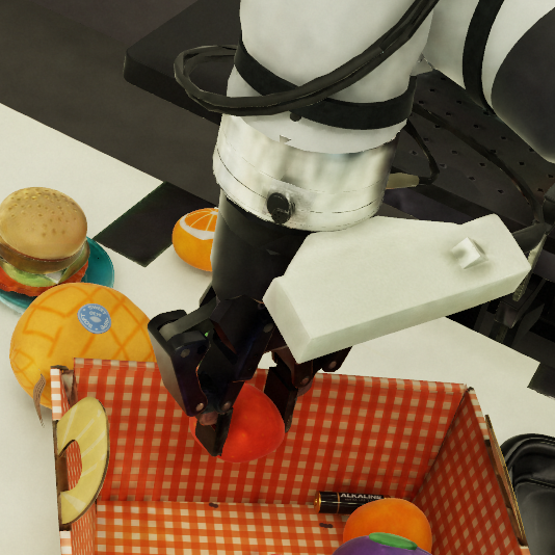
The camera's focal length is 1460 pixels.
Q: depth from camera for the point at (385, 45)
Use millimeters.
A: 637
Q: Distance from camera to the point at (273, 71): does it exceed 1400 millimetres? (Y/N)
A: N
Q: Is the point at (122, 253) at less than 2100 millimetres from the camera? (Y/N)
A: Y
Q: For this image, determine the depth of the toy hamburger at (41, 227). Use millimeters.
A: 1028
Q: What's the as-the-crow-flies distance from the point at (122, 253) to the toy hamburger at (41, 227)? Use millimeters.
A: 111
